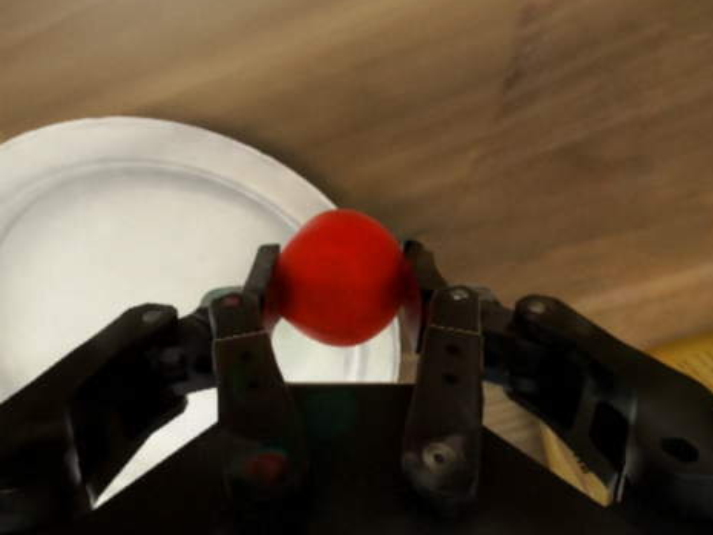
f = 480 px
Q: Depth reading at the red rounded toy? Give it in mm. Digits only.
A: 140
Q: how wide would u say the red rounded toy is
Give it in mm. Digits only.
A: 41
